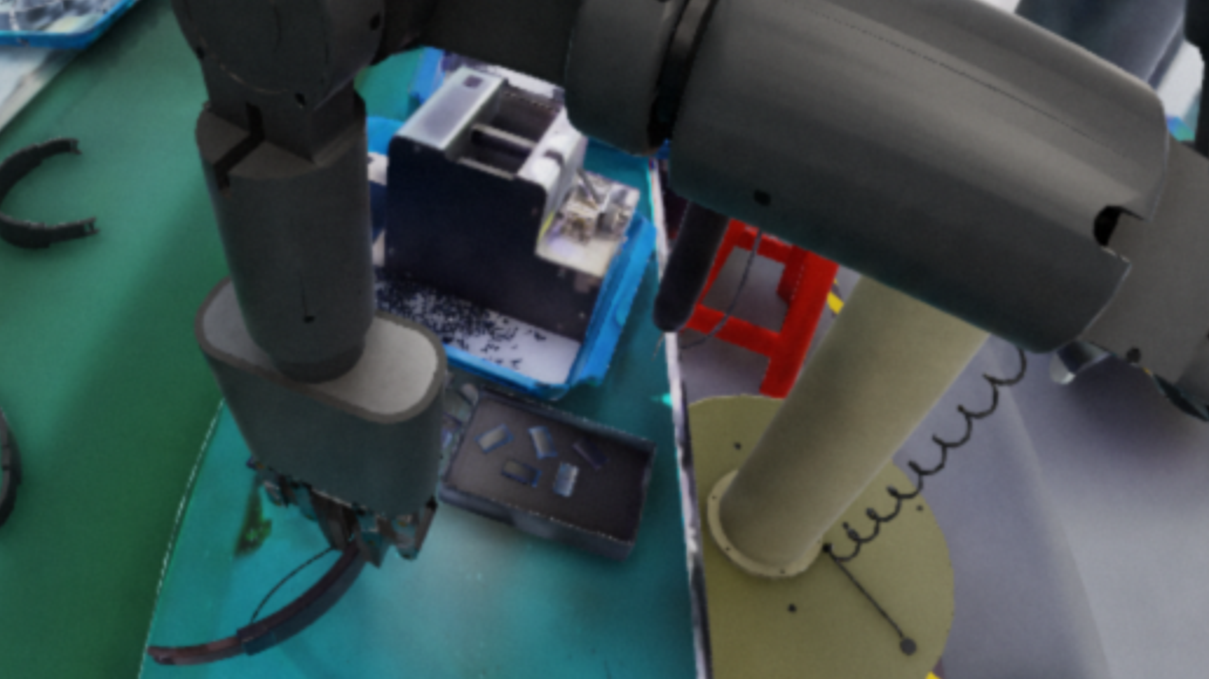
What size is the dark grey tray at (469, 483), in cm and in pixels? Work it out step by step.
Actual size ≈ 15.0 cm
Edge pixels: (457, 442), (644, 504)
Apparent size = √((644 − 457)² + (504 − 442)²) = 197 px
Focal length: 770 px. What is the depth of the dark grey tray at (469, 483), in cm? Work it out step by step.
Distance from the camera = focal length × actual size / apparent size = 770 × 15.0 / 197 = 58.6 cm
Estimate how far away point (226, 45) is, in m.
0.163
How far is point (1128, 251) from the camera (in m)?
0.136
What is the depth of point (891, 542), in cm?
112.8
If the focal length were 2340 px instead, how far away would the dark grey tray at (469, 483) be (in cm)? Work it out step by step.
Distance from the camera = focal length × actual size / apparent size = 2340 × 15.0 / 197 = 178.2 cm
